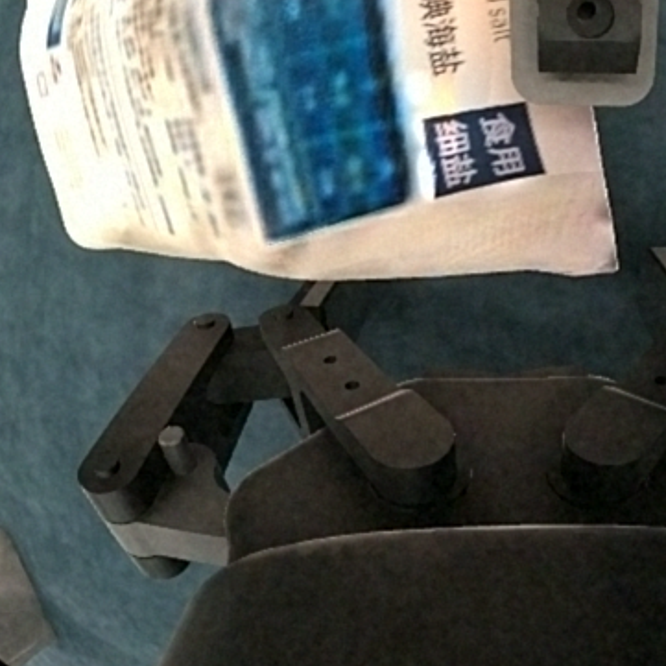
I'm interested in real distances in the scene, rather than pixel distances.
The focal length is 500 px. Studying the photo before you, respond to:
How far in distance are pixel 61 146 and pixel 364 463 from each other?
0.401ft

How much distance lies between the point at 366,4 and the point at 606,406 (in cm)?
7.4

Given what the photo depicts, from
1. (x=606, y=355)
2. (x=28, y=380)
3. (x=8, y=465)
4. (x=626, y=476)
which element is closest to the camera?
(x=626, y=476)

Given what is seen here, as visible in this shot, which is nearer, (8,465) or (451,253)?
(451,253)

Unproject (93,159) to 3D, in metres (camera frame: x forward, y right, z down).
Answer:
(0.119, -0.067, -0.040)

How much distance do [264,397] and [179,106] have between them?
0.068 meters

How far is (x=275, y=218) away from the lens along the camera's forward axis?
0.319ft

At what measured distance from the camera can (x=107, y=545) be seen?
250 mm

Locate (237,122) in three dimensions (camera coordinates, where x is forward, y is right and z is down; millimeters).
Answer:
(86, -19, -37)

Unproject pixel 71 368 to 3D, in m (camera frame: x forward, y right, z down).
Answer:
(0.226, -0.129, 0.024)

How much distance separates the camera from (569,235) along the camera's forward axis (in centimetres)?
9.7

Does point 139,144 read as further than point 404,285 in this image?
No

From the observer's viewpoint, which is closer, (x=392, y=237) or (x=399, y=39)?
(x=399, y=39)

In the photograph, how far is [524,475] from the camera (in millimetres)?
66

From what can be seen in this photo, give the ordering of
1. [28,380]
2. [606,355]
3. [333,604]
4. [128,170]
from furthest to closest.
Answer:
[28,380], [606,355], [128,170], [333,604]

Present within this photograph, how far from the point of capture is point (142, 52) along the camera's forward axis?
0.086m

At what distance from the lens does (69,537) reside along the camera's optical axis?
0.264m

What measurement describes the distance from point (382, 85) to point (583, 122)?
0.039m

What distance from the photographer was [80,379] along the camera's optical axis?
22.5cm

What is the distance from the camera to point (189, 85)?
0.085m

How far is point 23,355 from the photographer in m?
0.240

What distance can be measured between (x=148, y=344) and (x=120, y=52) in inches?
5.22

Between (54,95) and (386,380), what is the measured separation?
11.7 centimetres
